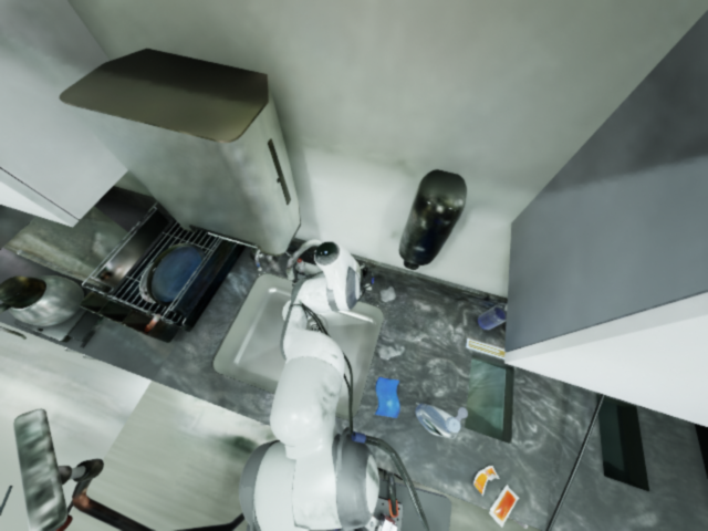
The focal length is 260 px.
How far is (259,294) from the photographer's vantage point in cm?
112.3

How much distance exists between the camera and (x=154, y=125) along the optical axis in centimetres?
42.4

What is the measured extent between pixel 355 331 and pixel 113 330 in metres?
0.89

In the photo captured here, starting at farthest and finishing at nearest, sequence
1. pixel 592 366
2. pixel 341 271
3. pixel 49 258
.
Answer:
pixel 49 258 > pixel 341 271 > pixel 592 366

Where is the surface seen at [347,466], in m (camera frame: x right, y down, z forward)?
(-0.009, 0.282, 0.369)

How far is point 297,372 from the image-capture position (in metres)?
0.43

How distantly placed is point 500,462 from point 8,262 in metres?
1.95

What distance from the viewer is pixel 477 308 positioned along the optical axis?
3.314 feet

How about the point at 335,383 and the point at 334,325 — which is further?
the point at 334,325

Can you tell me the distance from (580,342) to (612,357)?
0.05 m

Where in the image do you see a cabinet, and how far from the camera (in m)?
(645, 352), 0.289 m

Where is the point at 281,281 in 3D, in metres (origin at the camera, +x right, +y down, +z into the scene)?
(-0.306, 0.068, 1.114)

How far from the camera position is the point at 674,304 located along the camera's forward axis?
0.23 m

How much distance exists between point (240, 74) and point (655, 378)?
796mm

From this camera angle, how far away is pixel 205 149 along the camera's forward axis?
0.44 meters

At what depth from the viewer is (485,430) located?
995mm

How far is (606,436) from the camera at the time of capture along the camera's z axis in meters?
0.98
